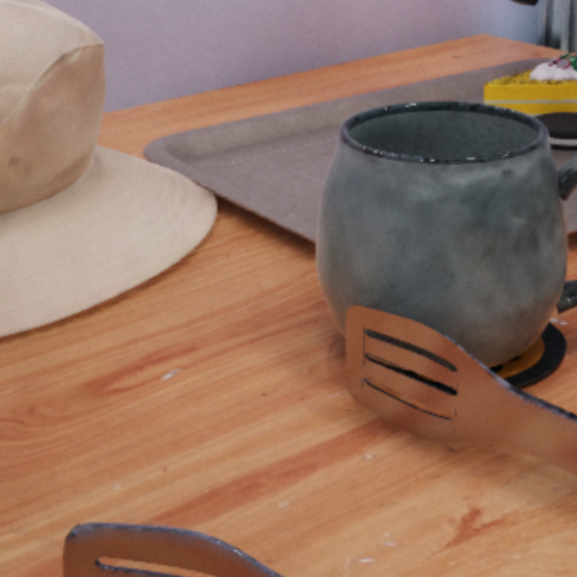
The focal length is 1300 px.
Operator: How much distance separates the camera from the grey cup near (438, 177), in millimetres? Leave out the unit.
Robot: 456
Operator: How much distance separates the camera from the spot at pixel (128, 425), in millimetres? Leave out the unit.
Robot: 477
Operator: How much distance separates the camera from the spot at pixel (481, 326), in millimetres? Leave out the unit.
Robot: 471
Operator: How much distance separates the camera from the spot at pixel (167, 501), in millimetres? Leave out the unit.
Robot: 430
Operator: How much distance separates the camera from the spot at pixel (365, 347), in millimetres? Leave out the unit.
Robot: 464
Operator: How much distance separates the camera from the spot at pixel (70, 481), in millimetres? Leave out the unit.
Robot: 444
